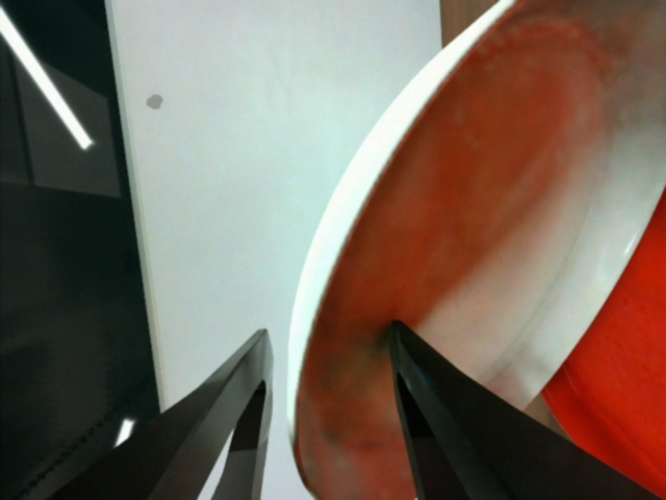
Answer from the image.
What depth does the camera see the surface at [102, 436] at? No need to be exact. Use a full sentence. Answer: The distance from the camera to the surface at [102, 436] is 39 centimetres.
What distance separates the surface at [639, 222] from the camera? No need to be exact. Use a full sentence. Answer: The surface at [639, 222] lies at roughly 14 centimetres from the camera.
If I'm looking through this camera, how far away is the surface at [449, 432]? No need to be exact. Use a full sentence. Answer: The surface at [449, 432] is at a depth of 5 centimetres.
So how far away from us is the surface at [578, 227] in this picture? No need to be exact. Use a full sentence. Answer: The z-distance from the camera to the surface at [578, 227] is 15 centimetres.
Straight-line distance, the surface at [578, 227] to the surface at [449, 432]? No need to be exact. Use a full sentence. Answer: The actual distance between the surface at [578, 227] and the surface at [449, 432] is close to 15 centimetres.
